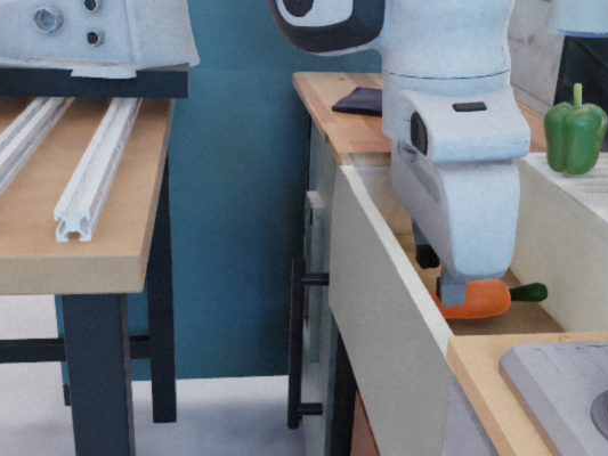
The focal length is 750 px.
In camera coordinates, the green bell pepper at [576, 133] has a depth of 59 centimeters.
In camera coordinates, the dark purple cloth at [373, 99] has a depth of 83 centimeters.
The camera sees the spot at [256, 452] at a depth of 109 centimeters.
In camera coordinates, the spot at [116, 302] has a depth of 45 centimeters.
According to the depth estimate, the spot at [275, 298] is 116 centimeters from the camera.
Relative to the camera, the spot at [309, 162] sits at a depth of 103 centimeters.
